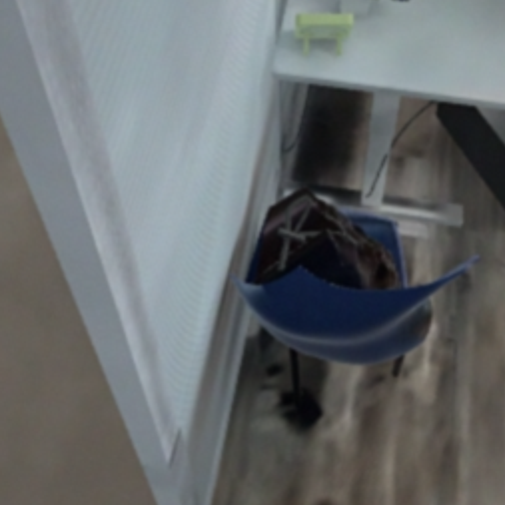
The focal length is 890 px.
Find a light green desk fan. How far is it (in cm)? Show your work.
Location: (330, 20)
Endpoints: (295, 34), (348, 34)
Size in the image = 348 − 295 = 53 px
Actual size ≈ 12.9 cm
Depth = focal length × actual size / size in the image = 890 × 12.9 / 53 = 216.6 cm
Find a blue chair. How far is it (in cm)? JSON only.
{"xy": [366, 322], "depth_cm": 178.4}
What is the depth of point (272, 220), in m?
2.211
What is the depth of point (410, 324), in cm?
196.5
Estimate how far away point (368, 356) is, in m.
1.991
